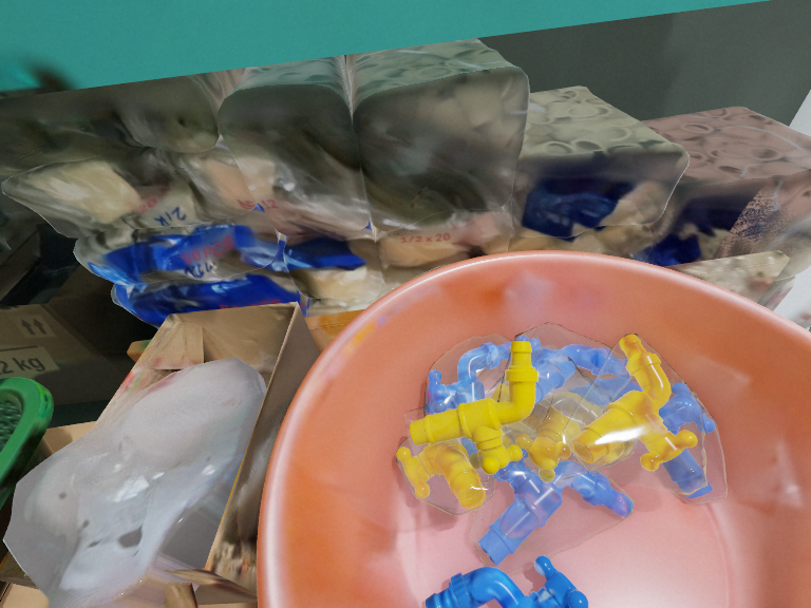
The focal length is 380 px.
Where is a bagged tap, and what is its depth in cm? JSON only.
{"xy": [635, 439], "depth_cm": 25.8}
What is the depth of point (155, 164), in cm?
30.8
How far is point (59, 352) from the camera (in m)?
0.529
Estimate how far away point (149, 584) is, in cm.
19.3
